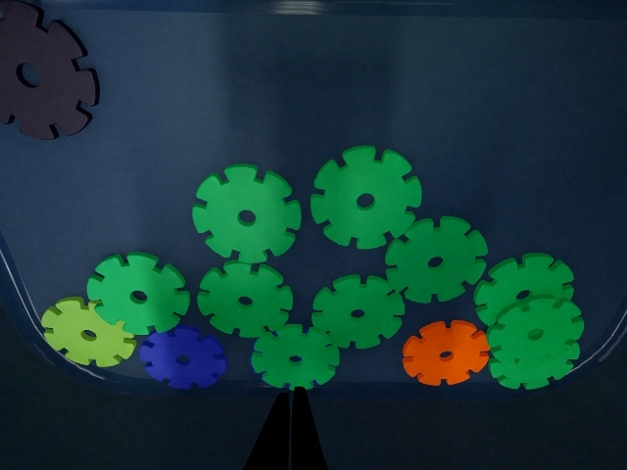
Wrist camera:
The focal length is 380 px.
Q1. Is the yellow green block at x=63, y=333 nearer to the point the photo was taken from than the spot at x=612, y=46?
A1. No

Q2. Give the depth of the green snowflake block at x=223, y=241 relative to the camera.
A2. 119 mm

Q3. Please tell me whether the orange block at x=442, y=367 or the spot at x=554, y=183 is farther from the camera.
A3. The orange block at x=442, y=367

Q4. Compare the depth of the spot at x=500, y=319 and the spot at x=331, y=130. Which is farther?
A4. The spot at x=500, y=319

